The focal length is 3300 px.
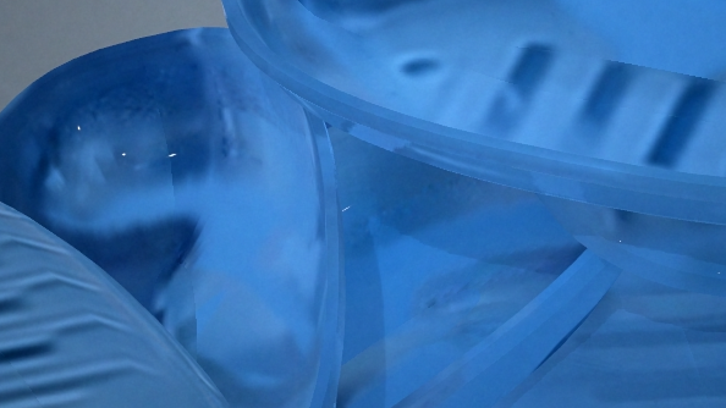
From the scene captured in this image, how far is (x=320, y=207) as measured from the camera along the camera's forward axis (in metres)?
0.47

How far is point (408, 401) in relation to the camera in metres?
0.45

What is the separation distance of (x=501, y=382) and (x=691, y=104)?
47 millimetres

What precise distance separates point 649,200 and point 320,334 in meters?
0.05

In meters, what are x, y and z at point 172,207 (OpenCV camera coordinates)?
(-0.028, 0.000, 0.492)

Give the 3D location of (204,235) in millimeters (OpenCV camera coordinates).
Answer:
(-23, 5, 485)

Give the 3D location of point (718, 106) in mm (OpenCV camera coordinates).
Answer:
(49, -14, 458)

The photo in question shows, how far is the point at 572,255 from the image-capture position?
1.612 ft

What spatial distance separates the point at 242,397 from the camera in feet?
1.50

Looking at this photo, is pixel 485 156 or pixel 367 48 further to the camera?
pixel 367 48

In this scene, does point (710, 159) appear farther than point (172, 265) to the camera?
No

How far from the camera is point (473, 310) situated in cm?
48.8

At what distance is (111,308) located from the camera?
41.9cm

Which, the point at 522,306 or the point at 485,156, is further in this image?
the point at 522,306

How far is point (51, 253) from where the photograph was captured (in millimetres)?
431

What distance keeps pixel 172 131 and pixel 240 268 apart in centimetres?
3.0

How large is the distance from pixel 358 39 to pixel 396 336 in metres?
0.05

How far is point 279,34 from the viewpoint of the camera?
1.532 feet

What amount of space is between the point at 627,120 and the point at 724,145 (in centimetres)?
1.4

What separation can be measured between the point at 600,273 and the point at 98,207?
79mm

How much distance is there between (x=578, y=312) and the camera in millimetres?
468
